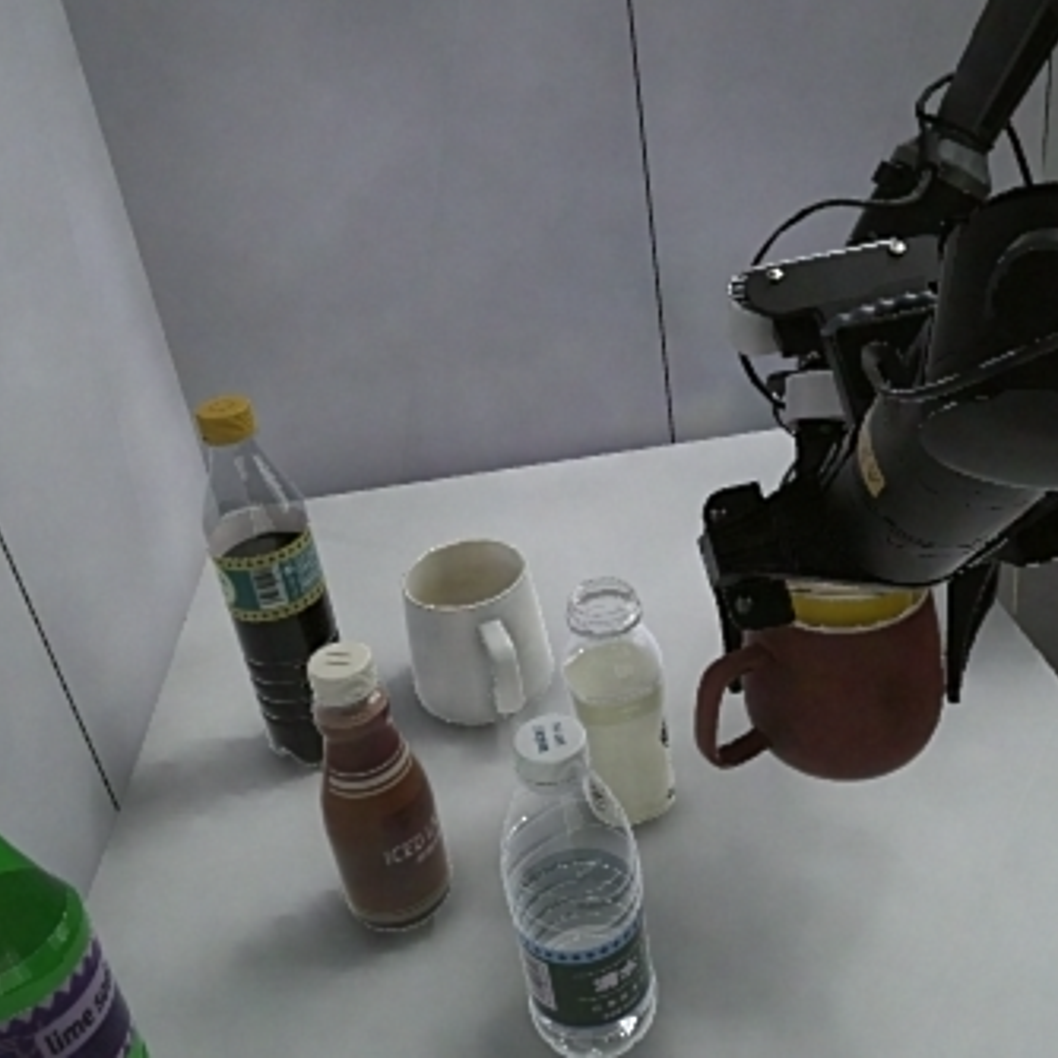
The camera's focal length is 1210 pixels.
Tell me how wide the white mug at pixel [495, 625] is. Use centimeters.
8.8 cm
What is the maximum extent of the white mug at pixel [495, 625], in centimeters?
12.3 cm
What width must the gripper clear to close on the brown coffee bottle at pixel [359, 739], in centimeters?
5.3 cm
Tell me how far into the scene the green soda bottle at pixel [20, 977] sits, measured from the camera. Use centimeters.
43.3 cm
Tell me how far into the scene the white mug at pixel [495, 625] sits, measured from the camera. Use centimeters.
74.7 cm
Depth reading at the brown coffee bottle at pixel [359, 739], in centimeters?
58.8 cm
